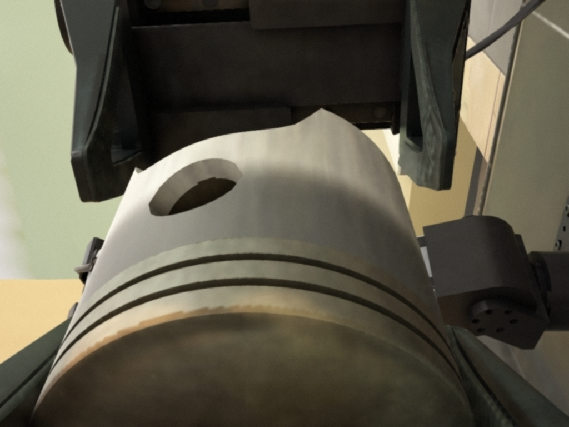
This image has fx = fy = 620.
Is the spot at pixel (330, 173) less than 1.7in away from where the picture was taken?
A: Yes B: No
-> B: No
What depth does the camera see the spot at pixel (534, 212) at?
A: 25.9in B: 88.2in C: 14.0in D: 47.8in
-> A: 25.9in
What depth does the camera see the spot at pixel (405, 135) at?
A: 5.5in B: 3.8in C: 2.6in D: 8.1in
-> D: 8.1in
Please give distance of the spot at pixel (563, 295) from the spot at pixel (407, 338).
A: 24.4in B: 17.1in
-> B: 17.1in
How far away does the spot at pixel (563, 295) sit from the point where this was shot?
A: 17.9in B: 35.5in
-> A: 17.9in
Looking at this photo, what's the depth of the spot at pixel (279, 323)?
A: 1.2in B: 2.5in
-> B: 2.5in
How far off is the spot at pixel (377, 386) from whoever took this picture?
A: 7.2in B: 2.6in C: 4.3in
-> B: 2.6in
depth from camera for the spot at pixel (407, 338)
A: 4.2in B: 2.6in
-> B: 2.6in
